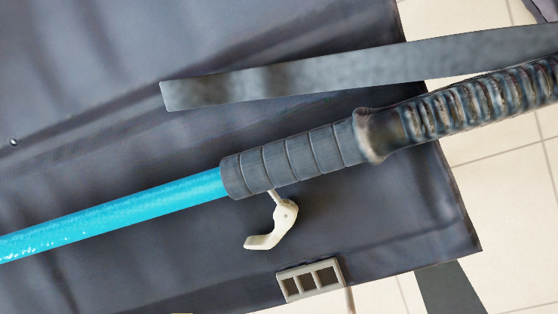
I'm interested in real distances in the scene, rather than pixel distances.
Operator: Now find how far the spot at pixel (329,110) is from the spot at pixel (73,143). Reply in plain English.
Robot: Taking depth into account, the spot at pixel (73,143) and the spot at pixel (329,110) are 162 mm apart.
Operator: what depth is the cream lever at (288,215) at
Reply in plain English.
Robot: The distance from the camera to the cream lever at (288,215) is 227 mm.
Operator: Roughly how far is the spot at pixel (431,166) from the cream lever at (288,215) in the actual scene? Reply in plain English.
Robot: The distance separating the spot at pixel (431,166) and the cream lever at (288,215) is roughly 84 mm.
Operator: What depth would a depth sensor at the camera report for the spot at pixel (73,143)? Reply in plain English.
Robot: Relative to the camera, the spot at pixel (73,143) sits at a depth of 256 mm.
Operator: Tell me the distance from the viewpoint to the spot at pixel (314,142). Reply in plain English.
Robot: Along the camera's viewing axis, the spot at pixel (314,142) is 207 mm out.
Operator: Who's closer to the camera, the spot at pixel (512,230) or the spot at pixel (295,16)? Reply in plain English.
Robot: Of the spot at pixel (512,230) and the spot at pixel (295,16), the shallower in depth is the spot at pixel (295,16).
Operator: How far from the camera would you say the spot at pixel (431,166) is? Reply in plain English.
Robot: The estimated depth of the spot at pixel (431,166) from the camera is 224 mm.
